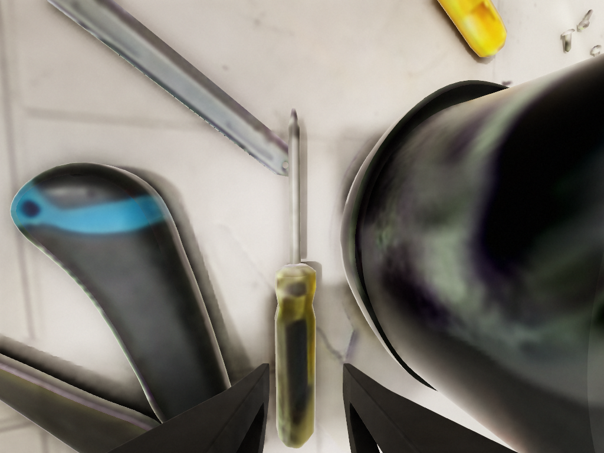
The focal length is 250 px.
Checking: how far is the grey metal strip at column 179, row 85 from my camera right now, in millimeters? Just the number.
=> 107
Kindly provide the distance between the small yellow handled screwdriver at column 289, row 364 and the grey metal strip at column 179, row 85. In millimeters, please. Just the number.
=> 131
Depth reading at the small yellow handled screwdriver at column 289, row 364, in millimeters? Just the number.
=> 117
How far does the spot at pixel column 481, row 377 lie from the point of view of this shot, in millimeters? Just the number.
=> 72
